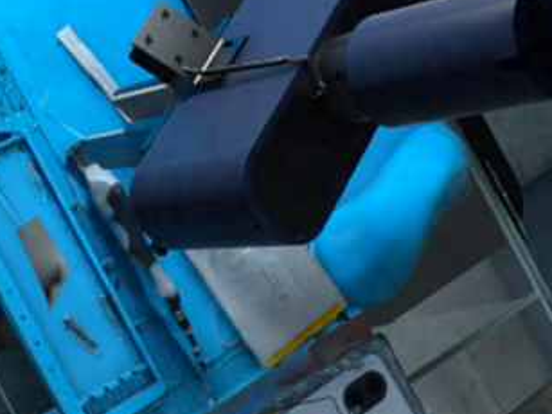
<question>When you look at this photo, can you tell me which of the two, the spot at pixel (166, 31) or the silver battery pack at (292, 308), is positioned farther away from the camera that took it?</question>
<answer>The silver battery pack at (292, 308).</answer>
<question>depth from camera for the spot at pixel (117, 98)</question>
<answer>70.1 centimetres.</answer>
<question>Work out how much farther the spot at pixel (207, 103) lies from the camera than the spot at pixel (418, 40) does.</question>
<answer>7.8 centimetres.</answer>
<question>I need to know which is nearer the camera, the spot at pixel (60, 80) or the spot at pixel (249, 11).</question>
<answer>The spot at pixel (249, 11).</answer>
